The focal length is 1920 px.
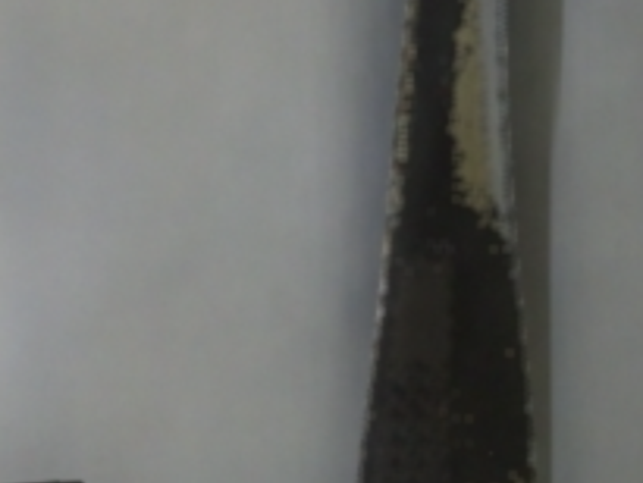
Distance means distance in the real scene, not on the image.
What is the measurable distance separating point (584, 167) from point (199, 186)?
0.123ft

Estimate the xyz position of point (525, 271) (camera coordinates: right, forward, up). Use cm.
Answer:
(2.0, 18.9, -0.3)

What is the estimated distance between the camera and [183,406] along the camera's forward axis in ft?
0.613

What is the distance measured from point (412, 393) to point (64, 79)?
4.5cm

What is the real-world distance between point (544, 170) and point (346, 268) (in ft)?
0.070

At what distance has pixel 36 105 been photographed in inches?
7.22

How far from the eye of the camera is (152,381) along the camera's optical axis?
0.611 feet

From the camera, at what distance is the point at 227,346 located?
0.613 ft

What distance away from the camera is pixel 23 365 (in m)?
0.185

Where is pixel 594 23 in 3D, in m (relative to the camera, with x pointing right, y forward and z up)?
(0.026, 0.188, 0.021)

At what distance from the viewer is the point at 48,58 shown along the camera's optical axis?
0.601 feet

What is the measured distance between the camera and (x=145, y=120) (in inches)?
7.27

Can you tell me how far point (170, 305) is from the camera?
0.610 feet

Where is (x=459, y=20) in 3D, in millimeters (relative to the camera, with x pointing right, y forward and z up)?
(12, 177, 20)

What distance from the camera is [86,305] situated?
185 mm
